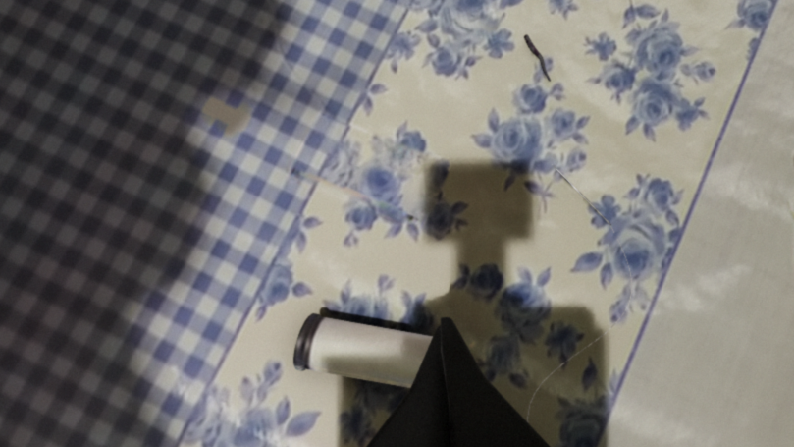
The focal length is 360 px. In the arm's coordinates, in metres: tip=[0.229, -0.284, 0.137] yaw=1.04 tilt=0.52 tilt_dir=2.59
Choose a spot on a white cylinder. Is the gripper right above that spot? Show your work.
White cylinder: at (378, 361)
Where the gripper would land: (442, 310)
Error right in the image ≈ -0.024 m
Error up in the image ≈ -0.014 m
Image right, in the arm's axes = (cos(yaw), sin(yaw)) = (cos(1.04), sin(1.04)) = (0.506, 0.862)
Image up, in the arm's axes = (-sin(yaw), cos(yaw)) = (-0.862, 0.506)
Move = error right × image right + error up × image up = -0.024 × (0.506, 0.862) + (-0.014) × (-0.862, 0.506) = (0.000, -0.028) m
Target = tip + move = (0.229, -0.284) + (0.000, -0.028) = (0.229, -0.312) m
Length of the move = √(0.000² + (-0.028)²) = 0.028 m
Lined up (within 0.02 m)? 0.028 ≥ 0.02, so no
